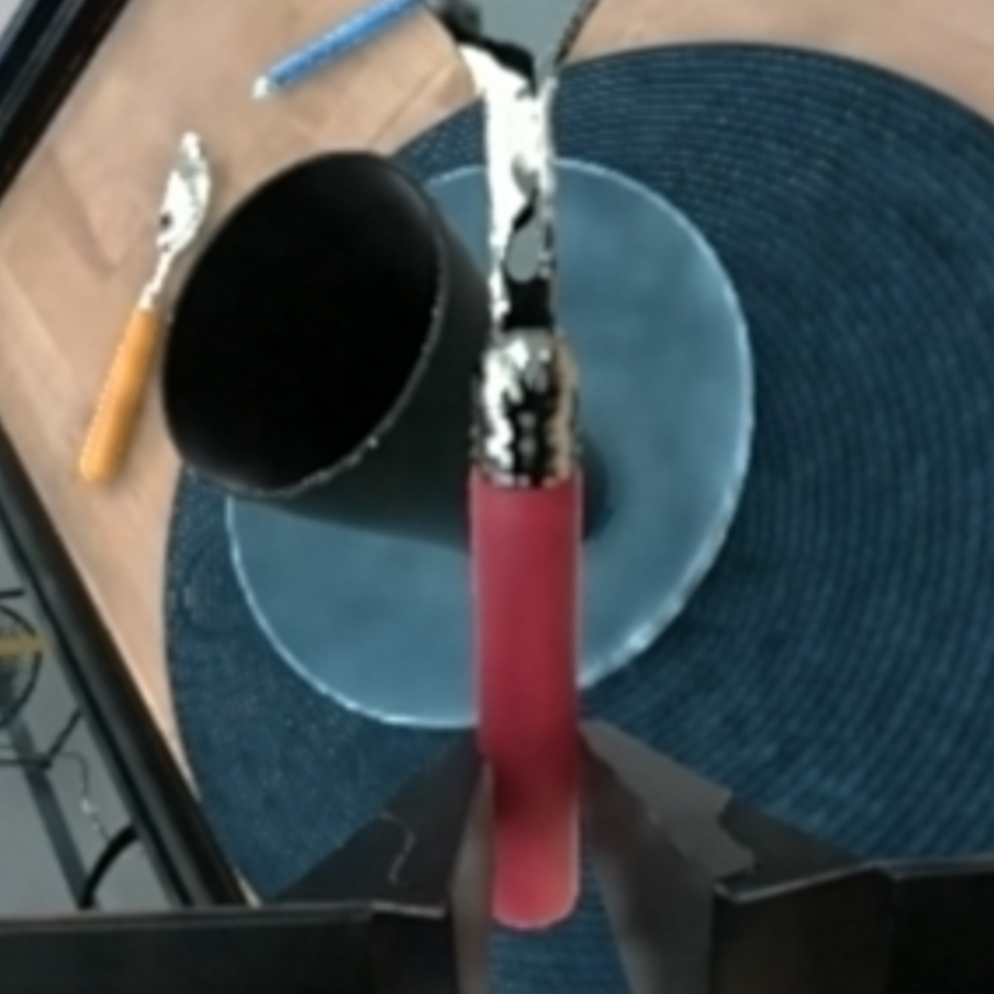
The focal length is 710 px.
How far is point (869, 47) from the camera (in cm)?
23.9
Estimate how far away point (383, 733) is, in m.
0.277
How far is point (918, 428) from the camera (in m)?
0.210
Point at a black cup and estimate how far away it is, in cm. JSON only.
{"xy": [376, 348], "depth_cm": 20.8}
